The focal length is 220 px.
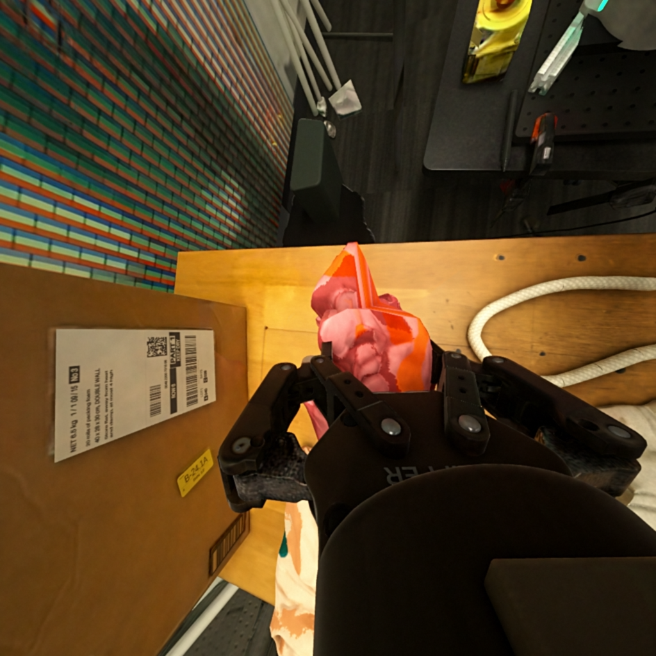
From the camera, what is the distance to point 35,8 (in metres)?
0.395

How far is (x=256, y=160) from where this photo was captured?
96.0 cm

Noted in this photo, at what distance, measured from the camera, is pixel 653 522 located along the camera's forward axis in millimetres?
196

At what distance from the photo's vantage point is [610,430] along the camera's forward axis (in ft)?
0.235

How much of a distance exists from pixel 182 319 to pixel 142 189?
56.7 cm

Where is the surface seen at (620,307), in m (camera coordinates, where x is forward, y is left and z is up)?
(0.243, -0.329, 0.023)

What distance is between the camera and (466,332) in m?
0.287

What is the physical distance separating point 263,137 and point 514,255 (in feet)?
3.863

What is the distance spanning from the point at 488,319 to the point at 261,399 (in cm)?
30.4

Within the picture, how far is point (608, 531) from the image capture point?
1.21 inches

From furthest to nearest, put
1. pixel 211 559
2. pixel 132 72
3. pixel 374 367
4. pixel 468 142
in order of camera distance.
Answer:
1. pixel 132 72
2. pixel 468 142
3. pixel 211 559
4. pixel 374 367

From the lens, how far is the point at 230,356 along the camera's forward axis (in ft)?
1.146

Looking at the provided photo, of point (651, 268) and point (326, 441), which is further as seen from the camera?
point (651, 268)

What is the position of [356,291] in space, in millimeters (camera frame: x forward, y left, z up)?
(159, -21, 27)

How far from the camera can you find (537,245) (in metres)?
0.268

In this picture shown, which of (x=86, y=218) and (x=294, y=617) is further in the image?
(x=86, y=218)

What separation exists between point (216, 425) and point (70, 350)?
0.194 meters
